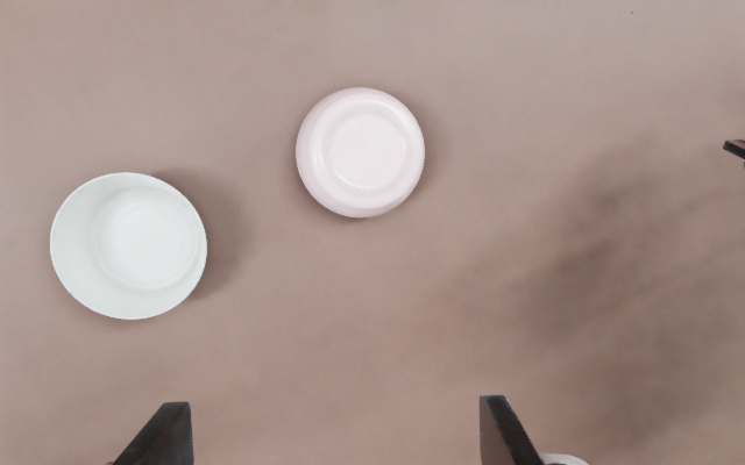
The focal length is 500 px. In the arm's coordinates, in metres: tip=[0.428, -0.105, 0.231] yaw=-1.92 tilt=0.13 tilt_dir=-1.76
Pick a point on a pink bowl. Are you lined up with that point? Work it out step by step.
Pink bowl: at (356, 138)
Where the gripper would land: (317, 251)
Error right in the picture ≈ 0.036 m
Error up in the picture ≈ 0.100 m
Picture right, in the arm's axes = (cos(yaw), sin(yaw)) = (cos(-1.92), sin(-1.92)) = (-0.342, -0.940)
Picture up, in the arm's axes = (-sin(yaw), cos(yaw)) = (0.940, -0.342)
Move = error right * picture right + error up * picture up = 0.036 * (-0.342, -0.940) + 0.100 * (0.940, -0.342) = (0.082, -0.068) m
New position = tip + move = (0.428, -0.105) + (0.082, -0.068) = (0.510, -0.173) m
Distance to move = sqrt(0.082^2 + (-0.068)^2) = 0.107 m
Lined up (within 0.02 m)? 0.107 >= 0.02, so no
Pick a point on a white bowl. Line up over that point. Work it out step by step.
White bowl: at (118, 272)
Where the gripper would land: (317, 251)
Error right in the picture ≈ -0.176 m
Error up in the picture ≈ -0.010 m
Picture right, in the arm's axes = (cos(yaw), sin(yaw)) = (cos(-1.92), sin(-1.92)) = (-0.342, -0.940)
Picture up, in the arm's axes = (-sin(yaw), cos(yaw)) = (0.940, -0.342)
Move = error right * picture right + error up * picture up = -0.176 * (-0.342, -0.940) + (-0.010) * (0.940, -0.342) = (0.051, 0.169) m
New position = tip + move = (0.428, -0.105) + (0.051, 0.169) = (0.479, 0.064) m
Distance to move = sqrt(0.051^2 + 0.169^2) = 0.177 m
Already lined up (within 0.02 m)? 0.177 >= 0.02, so no
